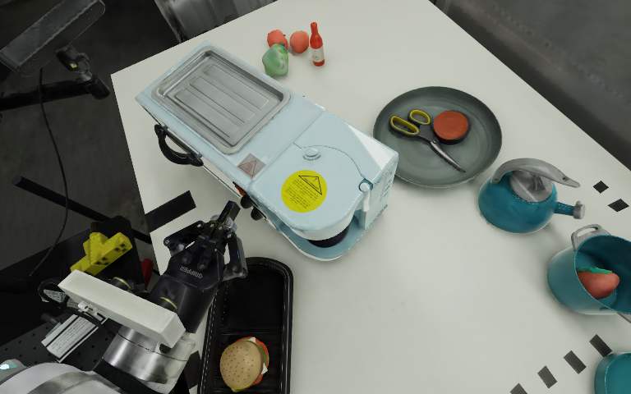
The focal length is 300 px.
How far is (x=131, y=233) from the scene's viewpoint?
2.233 feet

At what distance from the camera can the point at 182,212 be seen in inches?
26.28

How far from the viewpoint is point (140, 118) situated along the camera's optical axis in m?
0.804

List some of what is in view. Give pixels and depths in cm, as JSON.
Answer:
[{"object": "red bottle", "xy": [317, 41], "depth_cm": 73.4}, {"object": "teal kettle", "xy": [514, 208], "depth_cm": 52.1}, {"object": "toy hamburger", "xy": [235, 373], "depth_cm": 46.0}, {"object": "orange-red fruit", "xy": [296, 41], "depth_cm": 79.9}, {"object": "dark grey round pan", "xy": [481, 143], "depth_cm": 63.4}, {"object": "light blue appliance", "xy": [329, 156], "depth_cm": 43.3}]

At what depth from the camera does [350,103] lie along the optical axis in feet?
2.410

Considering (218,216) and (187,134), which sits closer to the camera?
(218,216)

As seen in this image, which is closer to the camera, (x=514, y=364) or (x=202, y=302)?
(x=202, y=302)

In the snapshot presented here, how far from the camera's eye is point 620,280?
1.617 feet

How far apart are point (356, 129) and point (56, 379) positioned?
424 mm

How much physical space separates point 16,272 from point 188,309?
0.575 m

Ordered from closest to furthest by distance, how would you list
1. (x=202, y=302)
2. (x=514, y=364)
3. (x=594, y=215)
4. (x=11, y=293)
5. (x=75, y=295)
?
(x=75, y=295) → (x=202, y=302) → (x=514, y=364) → (x=594, y=215) → (x=11, y=293)

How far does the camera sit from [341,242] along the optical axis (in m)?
0.550

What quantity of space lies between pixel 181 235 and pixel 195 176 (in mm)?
317

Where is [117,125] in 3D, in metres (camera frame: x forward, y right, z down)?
(1.869, -1.226, -0.441)

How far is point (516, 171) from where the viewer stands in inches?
20.65

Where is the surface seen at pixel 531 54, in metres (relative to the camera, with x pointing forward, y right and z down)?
(0.943, 0.677, -0.446)

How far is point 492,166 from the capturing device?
61.8 centimetres

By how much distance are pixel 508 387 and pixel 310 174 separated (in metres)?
0.447
